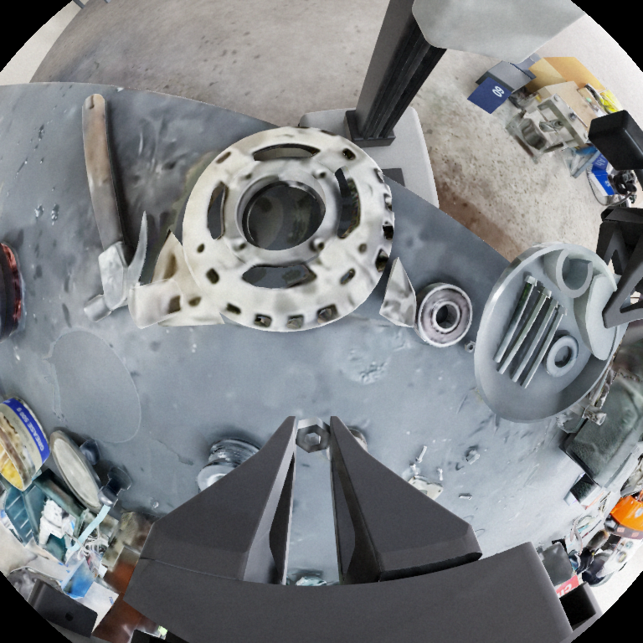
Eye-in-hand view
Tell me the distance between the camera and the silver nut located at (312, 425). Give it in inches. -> I'd estimate 4.0 inches.
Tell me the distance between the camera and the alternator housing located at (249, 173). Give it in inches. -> I'd estimate 5.2 inches.
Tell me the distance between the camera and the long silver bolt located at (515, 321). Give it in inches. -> I'd estimate 5.5 inches.
